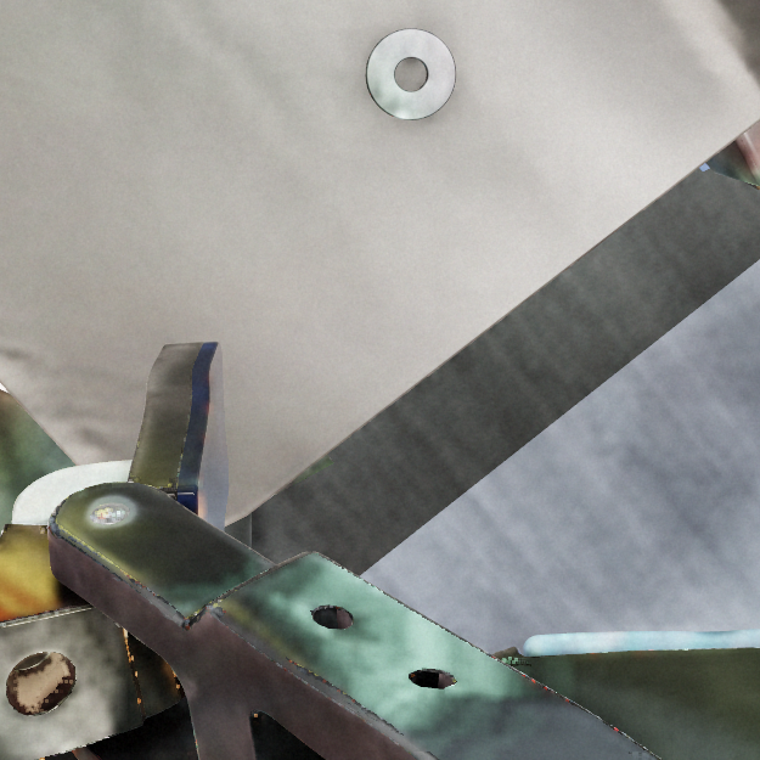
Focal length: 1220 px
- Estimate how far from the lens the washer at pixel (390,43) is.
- 25.6 centimetres.
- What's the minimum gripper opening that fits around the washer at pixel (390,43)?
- Around 1.9 centimetres, I'd say.
